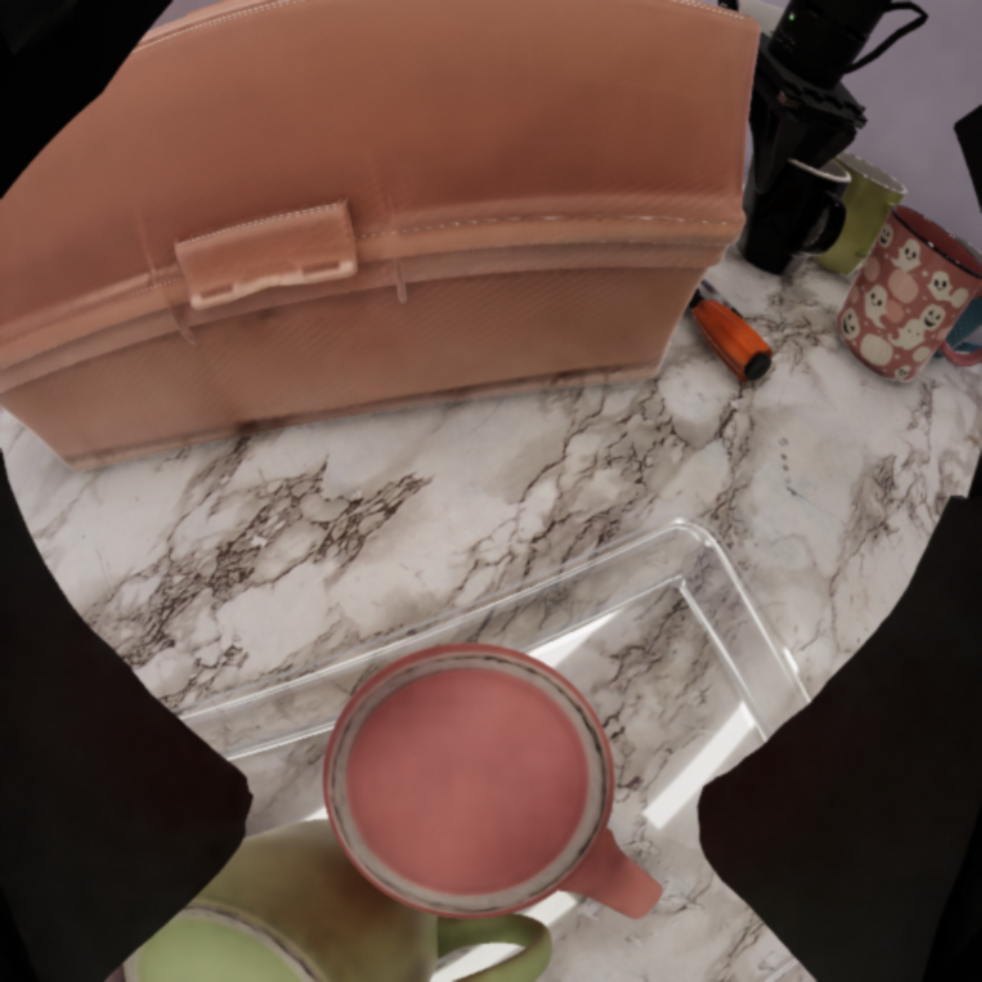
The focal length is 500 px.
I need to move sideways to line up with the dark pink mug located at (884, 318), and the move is 28.7 centimeters to the right.
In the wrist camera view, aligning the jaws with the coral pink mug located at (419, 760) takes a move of 1.1 centimeters to the left and 0.1 centimeters up.
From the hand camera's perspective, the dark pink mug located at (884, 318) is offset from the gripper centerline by 20.3 centimeters up.
